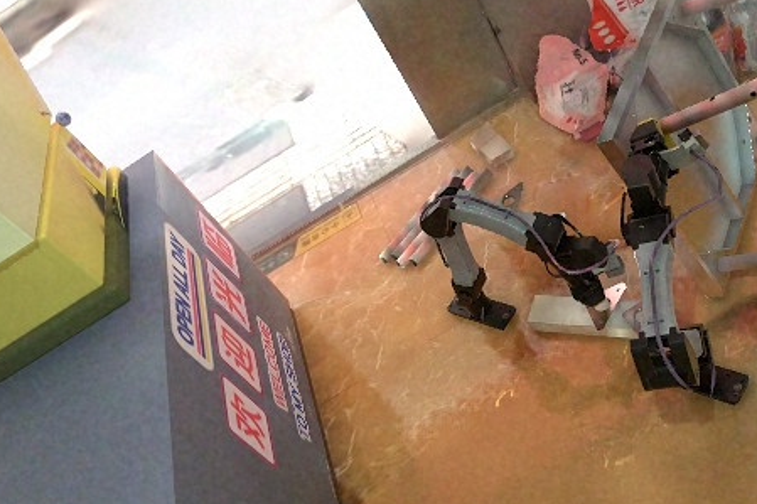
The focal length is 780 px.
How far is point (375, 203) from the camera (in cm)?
258.4
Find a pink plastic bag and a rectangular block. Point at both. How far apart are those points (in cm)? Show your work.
Pink plastic bag: pixel (577, 91), depth ≈ 226.5 cm
Rectangular block: pixel (479, 140), depth ≈ 246.6 cm
Difference in the image plane ≈ 29.1 cm
Depth difference = 246.6 - 226.5 = 20.1 cm
Distance = sqrt(difference in the image plane^2 + depth difference^2) = sqrt(29.1^2 + 20.1^2) = 35.4 cm
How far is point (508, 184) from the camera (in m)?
2.341
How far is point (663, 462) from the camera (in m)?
1.605
